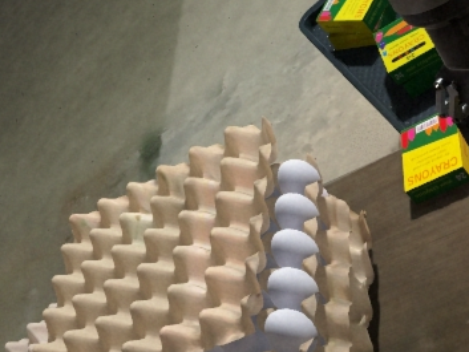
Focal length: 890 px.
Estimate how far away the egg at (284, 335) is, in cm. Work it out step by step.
True span ~ 4.0 cm
Edges: (273, 350), (301, 313)
Span in the image = sqrt((301 - 273)**2 + (350 - 313)**2) = 46 px
Depth = focal length * true span / span in the image = 890 * 4.0 / 46 = 77.4 cm
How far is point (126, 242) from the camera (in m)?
0.995
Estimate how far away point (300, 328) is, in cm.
75.8
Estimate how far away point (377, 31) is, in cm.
121.7
